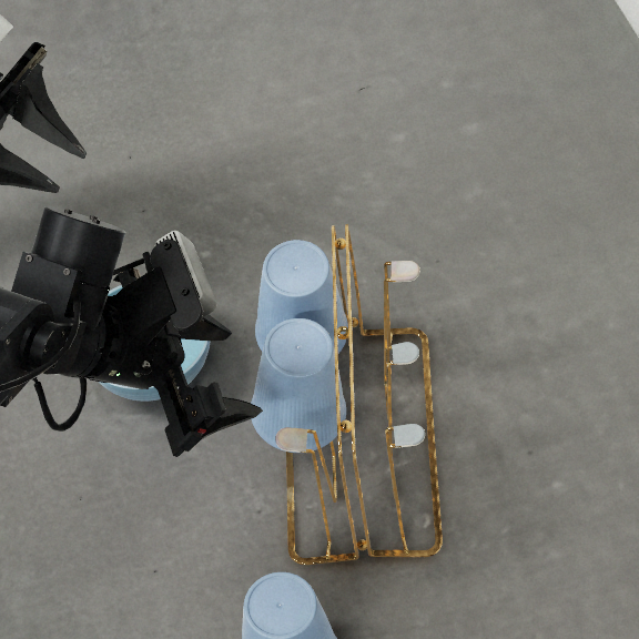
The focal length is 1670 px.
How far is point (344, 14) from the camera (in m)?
1.787
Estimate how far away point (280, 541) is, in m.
1.437
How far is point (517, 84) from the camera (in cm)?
170.0
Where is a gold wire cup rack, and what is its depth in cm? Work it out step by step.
Location: (290, 437)
Edge pixels: (341, 238), (363, 550)
Span in pixels = √((363 − 341)² + (550 − 238)²) = 313 px
Actual span ≈ 26.1 cm
Depth = focal length × actual span / span in pixels = 1670 × 26.1 / 313 = 139.3 cm
